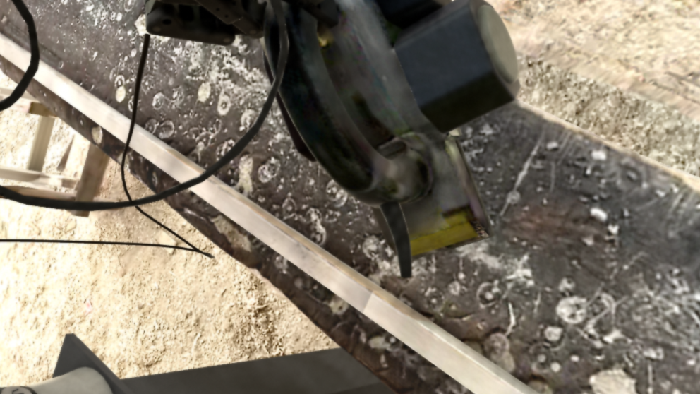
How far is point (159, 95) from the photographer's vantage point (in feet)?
2.786

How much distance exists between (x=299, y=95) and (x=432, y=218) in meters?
0.158

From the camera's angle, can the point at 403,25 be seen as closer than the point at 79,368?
Yes

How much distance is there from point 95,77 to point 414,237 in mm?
625

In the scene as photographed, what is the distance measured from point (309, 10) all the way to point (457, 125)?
0.433ft

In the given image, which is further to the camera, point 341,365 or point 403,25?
point 341,365

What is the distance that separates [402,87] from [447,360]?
23.6 centimetres

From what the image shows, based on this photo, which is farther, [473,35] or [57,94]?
[57,94]

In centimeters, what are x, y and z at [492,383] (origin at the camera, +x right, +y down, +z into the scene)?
(11.5, 15.0, 53.4)

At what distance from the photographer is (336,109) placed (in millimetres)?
421

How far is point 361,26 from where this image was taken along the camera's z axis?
464 millimetres

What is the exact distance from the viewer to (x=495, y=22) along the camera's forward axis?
457mm

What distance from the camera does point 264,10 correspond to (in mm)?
445

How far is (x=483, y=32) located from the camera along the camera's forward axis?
0.437 metres

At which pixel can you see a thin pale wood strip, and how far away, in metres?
[457,364], 0.553 metres

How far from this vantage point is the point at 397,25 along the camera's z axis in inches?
18.61

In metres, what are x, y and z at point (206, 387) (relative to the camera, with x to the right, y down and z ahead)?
(-0.222, 0.295, 1.004)

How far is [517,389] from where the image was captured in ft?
1.714
